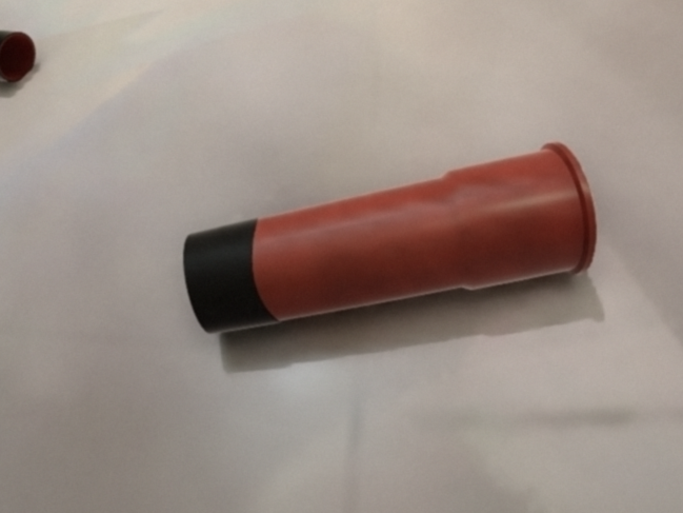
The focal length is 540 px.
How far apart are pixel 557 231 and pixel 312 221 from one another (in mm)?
76

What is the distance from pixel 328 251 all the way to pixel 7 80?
0.953 feet

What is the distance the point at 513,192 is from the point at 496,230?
0.013 meters

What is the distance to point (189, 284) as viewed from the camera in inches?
6.44

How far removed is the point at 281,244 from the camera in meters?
0.164

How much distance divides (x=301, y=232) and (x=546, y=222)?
7.5 centimetres

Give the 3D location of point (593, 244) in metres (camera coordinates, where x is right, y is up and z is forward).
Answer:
(0.079, 0.003, 0.158)

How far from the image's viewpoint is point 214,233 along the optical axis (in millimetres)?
172

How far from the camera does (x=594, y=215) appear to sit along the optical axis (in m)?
0.154

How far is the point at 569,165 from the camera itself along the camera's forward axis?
159 mm

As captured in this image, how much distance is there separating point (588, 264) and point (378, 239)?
0.070m

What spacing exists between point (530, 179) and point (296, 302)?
8.2 cm

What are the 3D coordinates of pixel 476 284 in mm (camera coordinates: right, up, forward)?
(43, -9, 169)

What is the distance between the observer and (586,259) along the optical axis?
162 mm

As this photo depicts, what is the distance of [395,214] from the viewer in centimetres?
16.3

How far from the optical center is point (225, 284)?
163 millimetres

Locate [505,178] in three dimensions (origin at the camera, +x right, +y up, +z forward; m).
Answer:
(0.051, 0.024, 0.161)

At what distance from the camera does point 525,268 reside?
16.5cm
